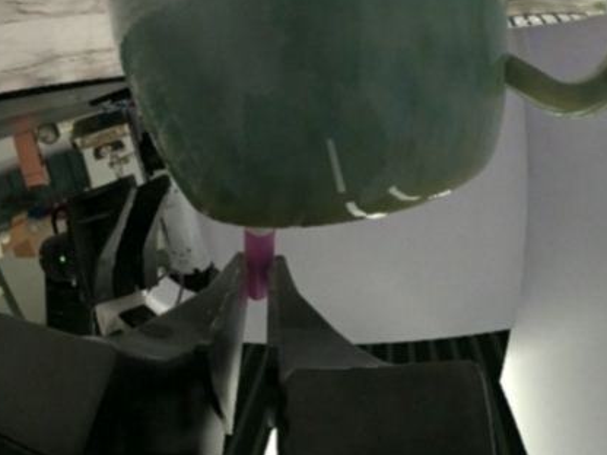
**Question:** depth of the green cup located at (321, 29)
Answer in m. Round it.
**Answer:** 0.05 m.

**Question:** Estimate how far from the lens the reddish-orange block located at (35, 172) is. Answer in m. Round it.
**Answer:** 0.69 m.

**Question:** Tell me the distance from the viewpoint to the point at (231, 229). Answer in m. Round it.
**Answer:** 1.07 m.

**Question:** What is the depth separation between the point at (104, 295) and the point at (101, 148), the farther of the two (m)? Round it.
**Answer:** 0.69 m.

**Question:** What is the direct line distance between the reddish-orange block located at (35, 172) and the point at (603, 101) (m)? Round it.
**Answer:** 0.96 m.

**Question:** Looking at this photo, what's the depth of the point at (603, 101) (m)? Round it.
**Answer:** 0.05 m.

**Question:** Give the depth of the point at (267, 218) relative to the camera. Answer in m. Round it.
**Answer:** 0.07 m.

